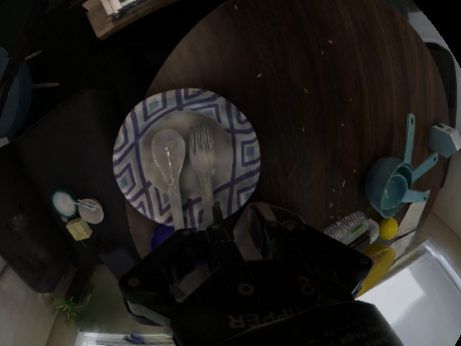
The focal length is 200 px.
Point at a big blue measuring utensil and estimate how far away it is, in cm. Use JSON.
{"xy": [381, 167], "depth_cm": 19.7}
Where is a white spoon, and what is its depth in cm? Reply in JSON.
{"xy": [162, 149], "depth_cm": 20.8}
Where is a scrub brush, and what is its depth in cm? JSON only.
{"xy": [349, 232], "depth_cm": 26.4}
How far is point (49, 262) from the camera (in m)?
0.92
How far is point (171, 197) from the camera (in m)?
0.21
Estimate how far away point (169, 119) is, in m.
0.20
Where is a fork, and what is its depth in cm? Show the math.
Location: (206, 166)
Edge pixels: (202, 125), (202, 206)
Size in pixels = 206 − 125 = 81 px
Real size ≈ 8.6 cm
Distance from the camera = focal length × real size / size in pixels = 200 × 8.6 / 81 = 21.2 cm
